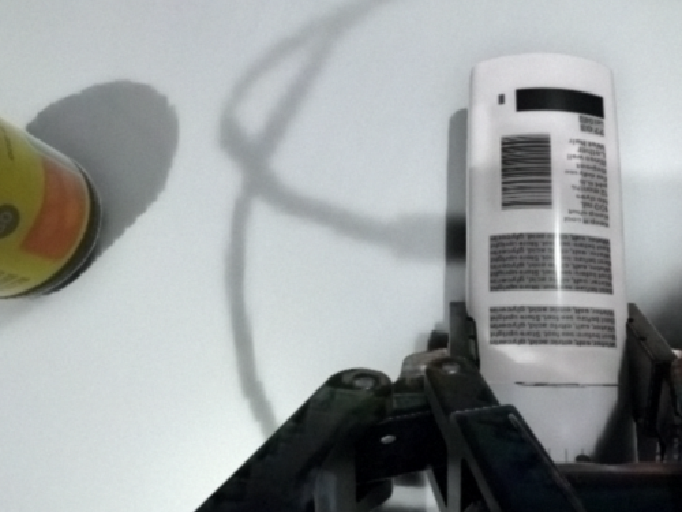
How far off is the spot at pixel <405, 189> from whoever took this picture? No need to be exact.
18 cm

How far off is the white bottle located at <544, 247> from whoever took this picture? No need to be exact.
14 cm

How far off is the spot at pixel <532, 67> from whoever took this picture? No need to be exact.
15 cm

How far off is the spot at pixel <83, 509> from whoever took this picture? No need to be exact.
18 cm

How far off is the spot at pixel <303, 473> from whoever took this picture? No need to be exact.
9 cm

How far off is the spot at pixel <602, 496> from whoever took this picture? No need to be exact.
8 cm

